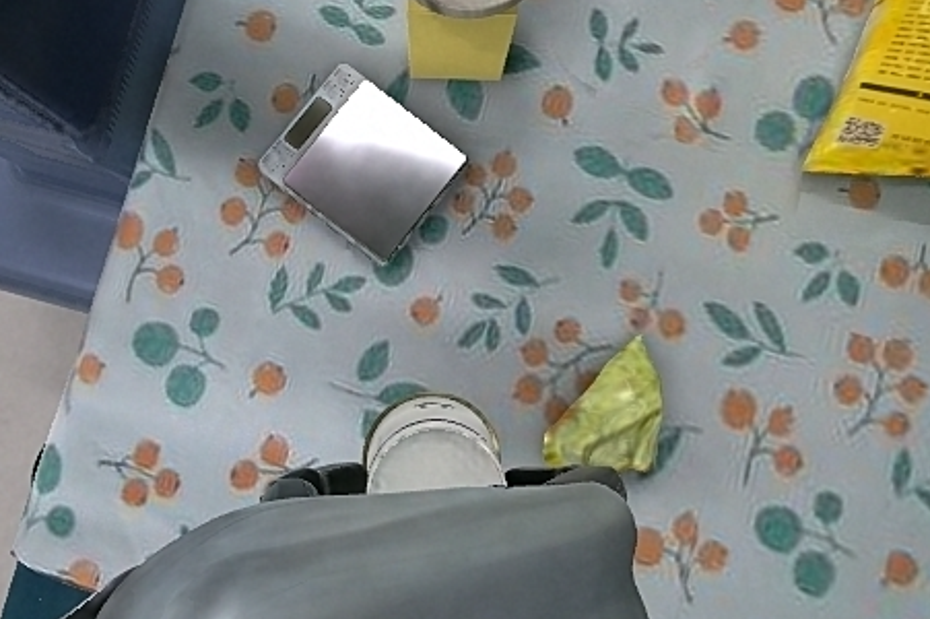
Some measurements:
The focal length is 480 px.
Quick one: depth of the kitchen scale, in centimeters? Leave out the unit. 35.2
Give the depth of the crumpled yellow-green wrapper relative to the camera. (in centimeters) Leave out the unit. 32.8
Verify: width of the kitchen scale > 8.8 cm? yes
